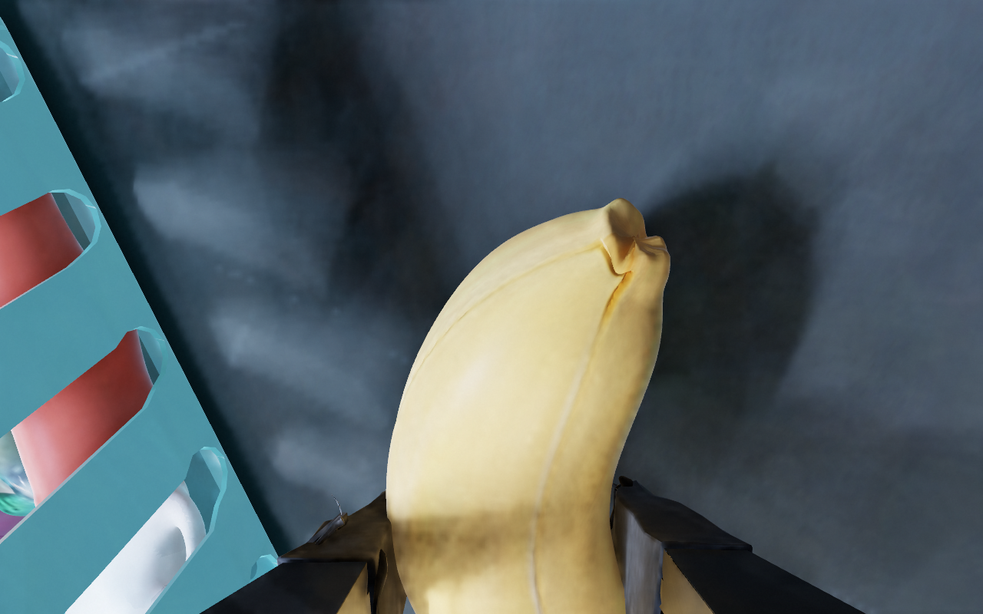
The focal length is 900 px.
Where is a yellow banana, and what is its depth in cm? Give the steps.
Location: (458, 503)
Edges: (404, 391), (633, 420)
Apparent size = √((633 − 404)² + (420 − 391)²) = 231 px
Real size ≈ 3.1 cm
Distance from the camera = focal length × real size ÷ apparent size = 900 × 3.1 ÷ 231 = 12.1 cm
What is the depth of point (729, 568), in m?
0.111
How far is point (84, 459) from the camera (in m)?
0.183
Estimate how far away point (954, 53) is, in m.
0.124
